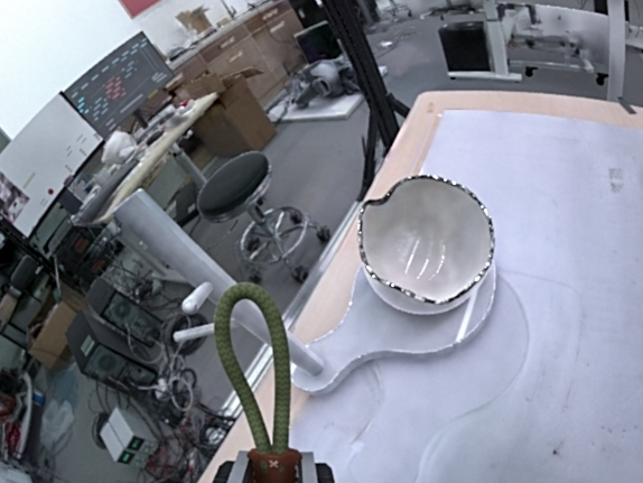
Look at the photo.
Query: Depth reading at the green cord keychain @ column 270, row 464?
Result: 10.0 cm.
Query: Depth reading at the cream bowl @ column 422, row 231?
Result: 34.2 cm.
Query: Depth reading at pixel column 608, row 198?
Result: 28.9 cm.
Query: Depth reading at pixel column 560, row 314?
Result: 25.0 cm.
